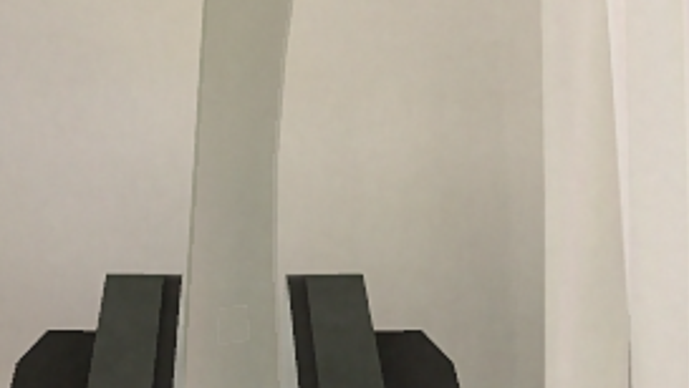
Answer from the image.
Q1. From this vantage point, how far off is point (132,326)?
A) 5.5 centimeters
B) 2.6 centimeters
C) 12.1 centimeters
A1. C)

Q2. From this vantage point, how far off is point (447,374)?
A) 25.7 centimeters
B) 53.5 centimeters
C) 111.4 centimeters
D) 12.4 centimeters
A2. D)

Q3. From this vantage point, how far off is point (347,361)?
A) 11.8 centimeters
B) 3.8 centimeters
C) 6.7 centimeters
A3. A)

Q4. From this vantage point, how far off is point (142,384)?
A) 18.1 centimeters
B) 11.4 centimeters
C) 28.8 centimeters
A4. B)

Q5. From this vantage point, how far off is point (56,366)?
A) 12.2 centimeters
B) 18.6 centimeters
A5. A)

